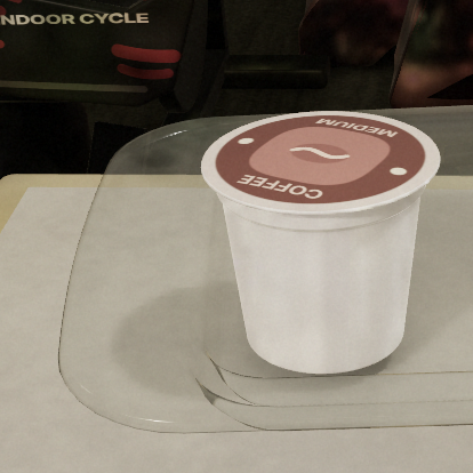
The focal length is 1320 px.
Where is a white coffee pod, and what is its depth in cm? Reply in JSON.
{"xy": [330, 223], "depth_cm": 26.3}
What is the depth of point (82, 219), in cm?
36.9
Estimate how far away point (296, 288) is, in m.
0.275
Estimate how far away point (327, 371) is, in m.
0.288
